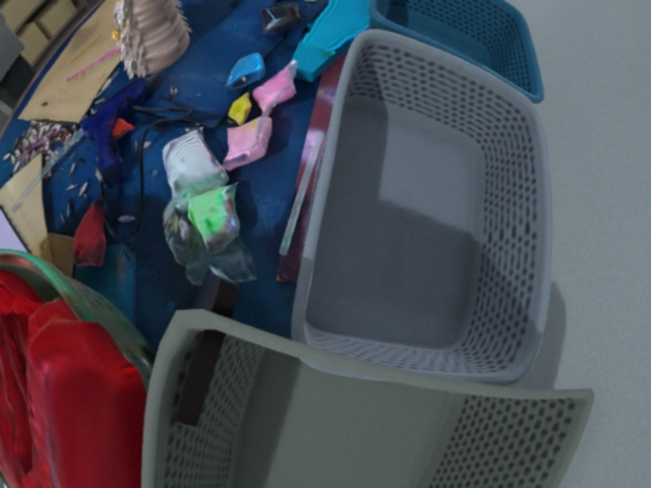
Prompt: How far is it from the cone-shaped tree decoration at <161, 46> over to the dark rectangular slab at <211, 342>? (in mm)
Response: 354 millimetres

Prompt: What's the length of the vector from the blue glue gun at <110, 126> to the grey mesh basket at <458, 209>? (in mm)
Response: 403 millimetres

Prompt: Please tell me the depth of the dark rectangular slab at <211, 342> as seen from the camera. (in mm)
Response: 108 millimetres

